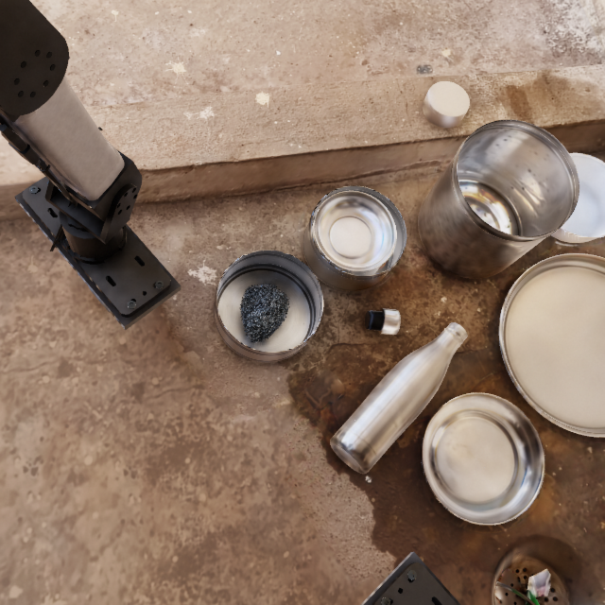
the small steel lid near (440,99) to the bottle cap near (390,323) straight line	34.1 cm.
the small crumpled wrapper near (535,582) camera range	100.7 cm.
the surface at (365,191) range from camera	103.6 cm.
depth at the steel water bottle near (384,427)	92.7 cm.
the small steel lid near (440,99) distance to camera	105.0 cm.
the surface at (137,33) or the surface at (60,60) in front	The surface at (60,60).
lens-to-tall steel container near (510,160) distance	105.3 cm.
depth reading for the bottle cap near (390,323)	100.8 cm.
